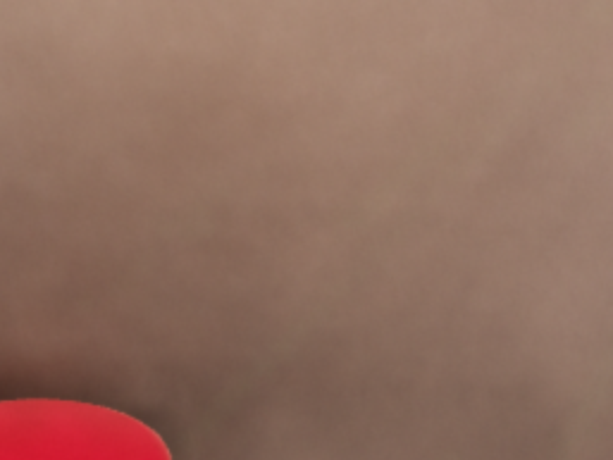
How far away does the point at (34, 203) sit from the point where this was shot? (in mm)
Approximately 138 mm.
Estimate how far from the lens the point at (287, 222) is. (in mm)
Approximately 161 mm.
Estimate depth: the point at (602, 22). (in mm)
Approximately 190 mm.
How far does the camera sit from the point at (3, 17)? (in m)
Approximately 0.134 m.
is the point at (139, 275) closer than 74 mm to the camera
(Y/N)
N.
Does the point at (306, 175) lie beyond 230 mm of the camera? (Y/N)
N.
